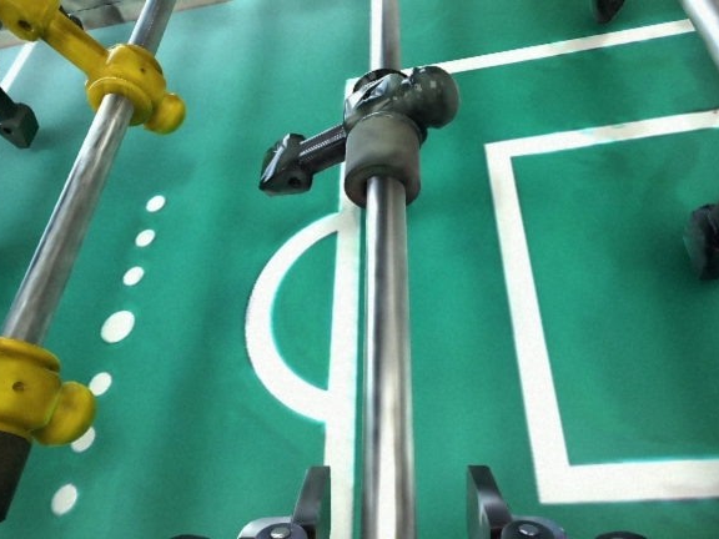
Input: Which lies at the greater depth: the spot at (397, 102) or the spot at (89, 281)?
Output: The spot at (89, 281).
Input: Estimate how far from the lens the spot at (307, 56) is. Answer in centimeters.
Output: Around 41.4 cm.
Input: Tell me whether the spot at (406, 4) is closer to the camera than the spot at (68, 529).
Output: Nope.
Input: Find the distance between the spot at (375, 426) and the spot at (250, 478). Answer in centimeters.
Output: Around 11.2 cm.
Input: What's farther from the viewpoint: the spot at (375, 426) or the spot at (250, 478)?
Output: The spot at (250, 478).
